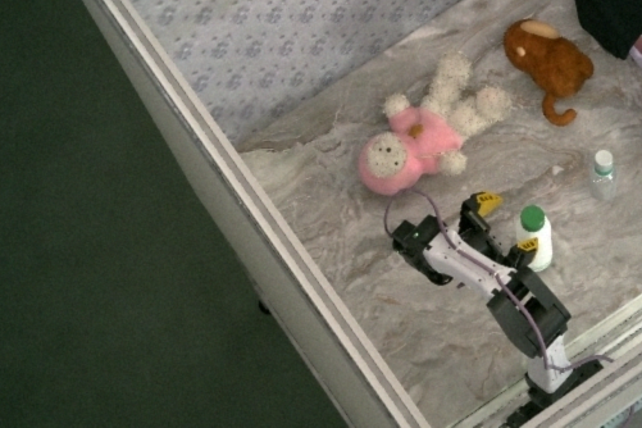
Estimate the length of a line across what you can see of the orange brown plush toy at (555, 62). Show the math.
Real size ≈ 10.8 cm
Opposite edges: (531, 79), (578, 48)
Size in pixels = √((578 - 531)² + (79 - 48)²) = 56 px
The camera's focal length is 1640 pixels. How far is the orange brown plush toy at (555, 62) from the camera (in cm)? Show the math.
Distance = focal length · real size / size in pixels = 1640 · 10.8 / 56 = 316.3 cm
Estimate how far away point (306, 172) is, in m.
3.184
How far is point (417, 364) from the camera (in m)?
3.007
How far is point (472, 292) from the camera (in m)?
3.050
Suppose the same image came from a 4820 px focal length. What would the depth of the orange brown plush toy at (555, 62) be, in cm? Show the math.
Distance = focal length · real size / size in pixels = 4820 · 10.8 / 56 = 929.6 cm
